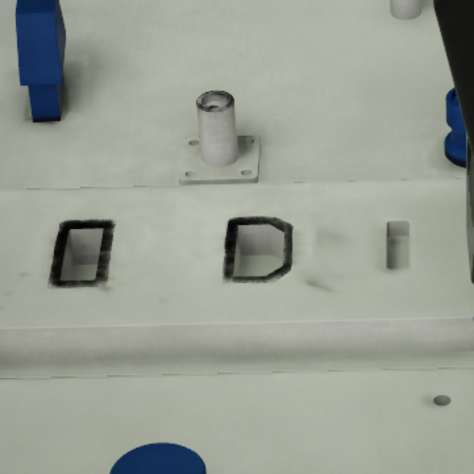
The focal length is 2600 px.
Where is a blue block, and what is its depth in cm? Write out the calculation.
Location: (45, 96)
Opposite edges: (18, 61), (64, 61)
Apparent size = 64 − 18 = 46 px
True size ≈ 1.1 cm
Depth = focal length × true size ÷ apparent size = 2600 × 1.1 ÷ 46 = 62.2 cm
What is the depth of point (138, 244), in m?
0.543
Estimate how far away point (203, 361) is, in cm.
52.4
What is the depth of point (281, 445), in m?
0.489
